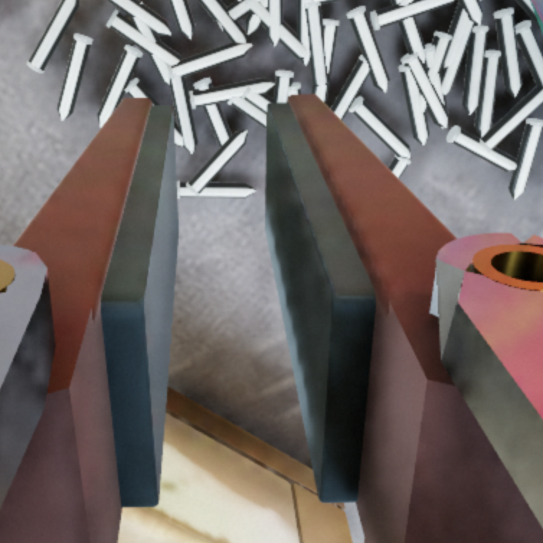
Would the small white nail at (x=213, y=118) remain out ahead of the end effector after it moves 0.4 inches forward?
yes
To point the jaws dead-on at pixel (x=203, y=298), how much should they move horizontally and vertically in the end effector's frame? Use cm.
left 0.3 centimetres; down 3.3 centimetres
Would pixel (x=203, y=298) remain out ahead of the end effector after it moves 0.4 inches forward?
yes
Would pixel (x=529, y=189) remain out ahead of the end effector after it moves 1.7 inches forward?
no
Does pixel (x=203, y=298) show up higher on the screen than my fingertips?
no
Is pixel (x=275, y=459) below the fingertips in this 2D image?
yes
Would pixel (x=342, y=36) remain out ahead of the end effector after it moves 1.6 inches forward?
no
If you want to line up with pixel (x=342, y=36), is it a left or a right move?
right
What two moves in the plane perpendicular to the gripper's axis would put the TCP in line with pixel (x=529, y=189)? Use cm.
right 5.7 centimetres; down 1.1 centimetres
